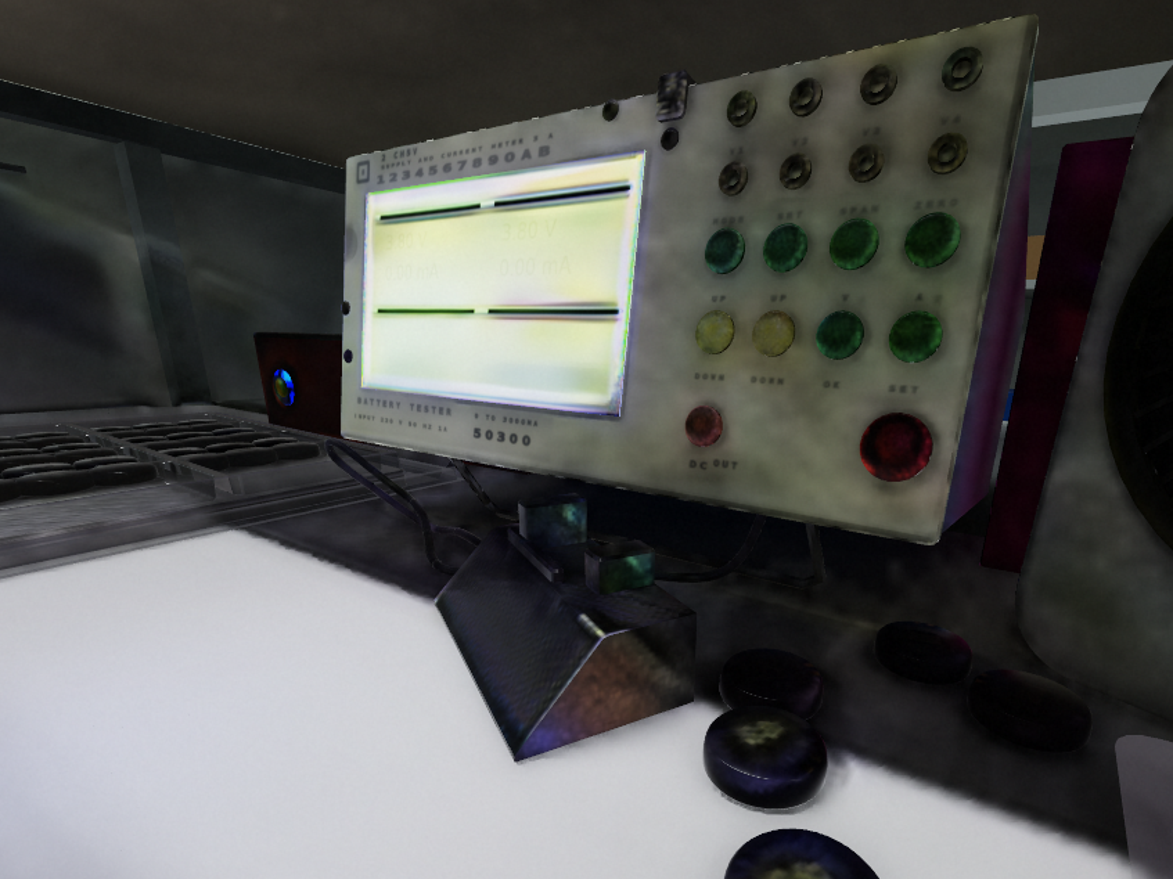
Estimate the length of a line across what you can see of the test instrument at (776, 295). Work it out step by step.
Actual span ≈ 30.2 cm
Edges: (343, 280), (1024, 305)
Span in the image = √((1024 - 343)² + (305 - 280)²) = 681 px
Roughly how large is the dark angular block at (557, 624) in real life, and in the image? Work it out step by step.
Actual span ≈ 6.7 cm
Edges: (468, 669), (654, 576)
Span in the image = √((654 - 468)² + (669 - 576)²) = 208 px
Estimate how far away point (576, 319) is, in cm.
22.1
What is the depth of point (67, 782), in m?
0.141
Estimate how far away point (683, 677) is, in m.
0.174
